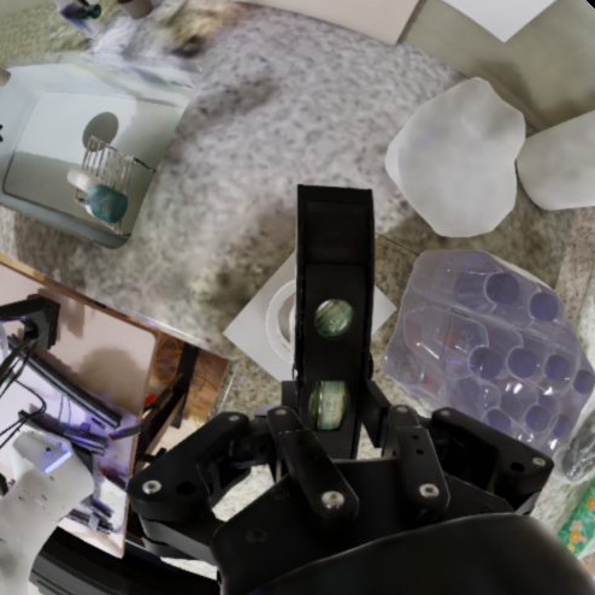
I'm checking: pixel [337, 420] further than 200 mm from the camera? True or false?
False
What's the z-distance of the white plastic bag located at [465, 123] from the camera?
About 18.7 cm
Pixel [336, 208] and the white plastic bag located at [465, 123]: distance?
About 14.7 cm
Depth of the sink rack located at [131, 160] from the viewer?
About 41.6 cm
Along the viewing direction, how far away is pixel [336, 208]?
About 15.0 cm
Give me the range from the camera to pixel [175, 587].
About 106.6 cm
